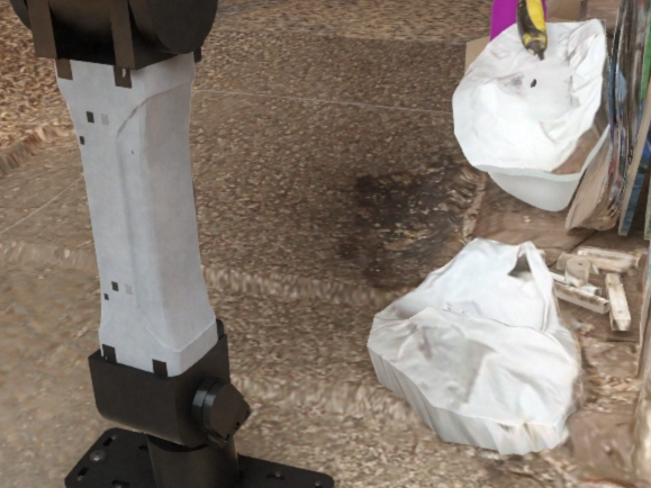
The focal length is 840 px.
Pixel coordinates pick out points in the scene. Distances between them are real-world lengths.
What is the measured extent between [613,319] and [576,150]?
0.697 ft

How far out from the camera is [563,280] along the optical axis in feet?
2.769

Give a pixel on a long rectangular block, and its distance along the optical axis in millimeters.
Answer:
(573, 295), 826 millimeters

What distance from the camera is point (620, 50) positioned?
2.670ft

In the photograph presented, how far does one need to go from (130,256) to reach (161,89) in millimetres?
102

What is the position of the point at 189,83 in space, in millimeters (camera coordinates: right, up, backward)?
(-77, 90, -481)

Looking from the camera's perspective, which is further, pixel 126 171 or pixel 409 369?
pixel 409 369

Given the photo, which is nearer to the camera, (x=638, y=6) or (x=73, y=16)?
(x=73, y=16)

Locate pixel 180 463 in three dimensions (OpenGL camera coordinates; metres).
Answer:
(-0.101, -0.154, -0.590)

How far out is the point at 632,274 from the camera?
0.867 m

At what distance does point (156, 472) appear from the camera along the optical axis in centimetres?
60.9

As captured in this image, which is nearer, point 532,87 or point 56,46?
point 56,46

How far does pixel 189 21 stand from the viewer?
17.61 inches

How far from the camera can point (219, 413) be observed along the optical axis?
0.552 metres

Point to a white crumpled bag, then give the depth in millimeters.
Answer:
[513,134], 946 millimeters

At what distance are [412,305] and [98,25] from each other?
1.393 feet

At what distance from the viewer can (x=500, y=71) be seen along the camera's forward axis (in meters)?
1.017

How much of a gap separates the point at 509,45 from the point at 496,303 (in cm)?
40.2

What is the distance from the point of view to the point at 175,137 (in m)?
0.487
